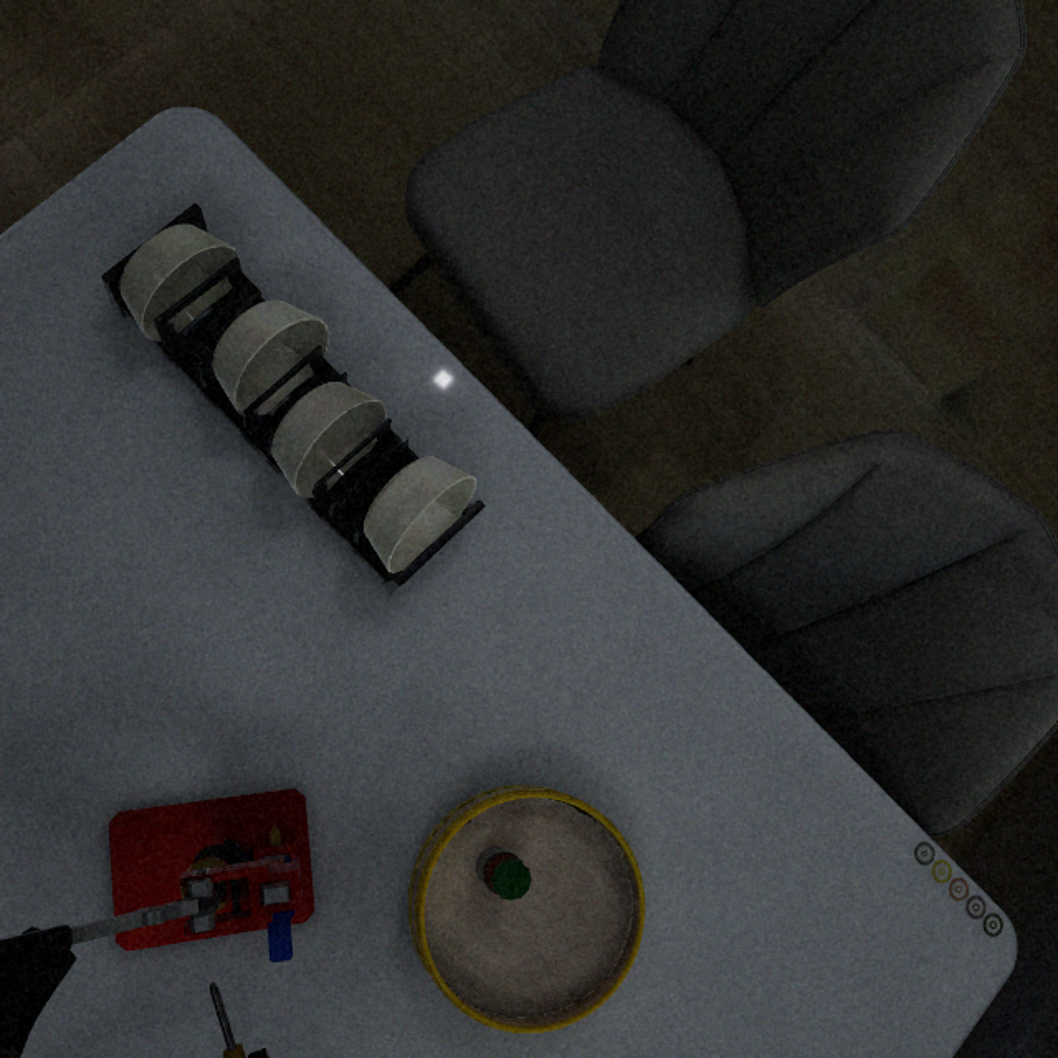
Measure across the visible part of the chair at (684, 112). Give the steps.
Physical size: about 42.7 cm
Edge pixels: (618, 8), (794, 285)
Size in pixels = sqrt((794 - 618)^2 + (285 - 8)^2) = 328 px
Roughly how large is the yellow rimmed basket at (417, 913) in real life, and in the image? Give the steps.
Physical size: about 21.7 cm
Edge pixels: (525, 785), (525, 1033)
Size in pixels = 1033 - 785 = 248 px
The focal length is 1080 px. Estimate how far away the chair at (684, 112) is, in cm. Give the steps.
Distance from the camera = focal length * physical size / size in pixels = 1080 * 42.7 / 328 = 140.6 cm
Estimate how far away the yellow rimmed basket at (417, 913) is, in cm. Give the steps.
Distance from the camera = focal length * physical size / size in pixels = 1080 * 21.7 / 248 = 94.5 cm
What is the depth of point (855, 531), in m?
1.14
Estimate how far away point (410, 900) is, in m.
1.00
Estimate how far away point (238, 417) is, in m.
1.03
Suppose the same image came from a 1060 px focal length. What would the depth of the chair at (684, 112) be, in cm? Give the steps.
Distance from the camera = focal length * physical size / size in pixels = 1060 * 42.7 / 328 = 138.0 cm
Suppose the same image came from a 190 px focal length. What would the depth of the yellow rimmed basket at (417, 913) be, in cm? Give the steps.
Distance from the camera = focal length * physical size / size in pixels = 190 * 21.7 / 248 = 16.6 cm
